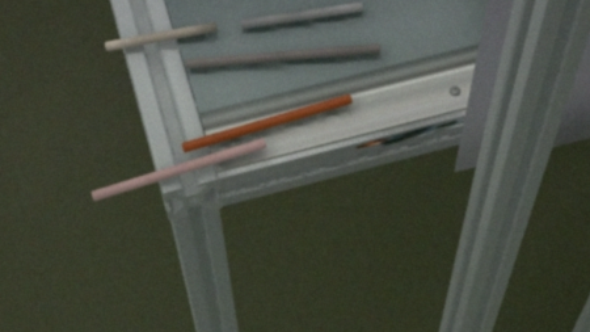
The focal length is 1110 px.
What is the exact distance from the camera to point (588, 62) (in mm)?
862

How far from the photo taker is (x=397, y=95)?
906 mm

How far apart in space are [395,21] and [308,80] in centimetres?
9.6

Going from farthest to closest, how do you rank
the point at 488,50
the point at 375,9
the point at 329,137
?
the point at 375,9, the point at 329,137, the point at 488,50

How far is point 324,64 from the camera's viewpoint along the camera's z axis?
3.031ft

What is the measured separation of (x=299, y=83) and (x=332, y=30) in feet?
0.202

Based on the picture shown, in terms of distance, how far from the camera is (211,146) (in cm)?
88.3

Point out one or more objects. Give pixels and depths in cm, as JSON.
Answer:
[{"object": "pink rod", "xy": [121, 188], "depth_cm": 85.9}]

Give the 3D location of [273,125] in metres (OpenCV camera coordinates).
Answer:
(-0.017, -0.032, 0.883)

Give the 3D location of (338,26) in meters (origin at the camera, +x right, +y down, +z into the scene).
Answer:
(0.037, -0.118, 0.945)

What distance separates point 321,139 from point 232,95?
85 mm

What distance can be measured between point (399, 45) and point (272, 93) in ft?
0.384

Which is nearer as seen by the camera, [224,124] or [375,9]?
[224,124]

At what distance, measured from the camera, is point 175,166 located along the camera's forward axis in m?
0.864

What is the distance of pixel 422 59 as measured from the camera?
92.5 cm

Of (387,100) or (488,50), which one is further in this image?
(387,100)

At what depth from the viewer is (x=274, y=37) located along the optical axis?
940mm

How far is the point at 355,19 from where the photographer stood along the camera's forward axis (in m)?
0.949
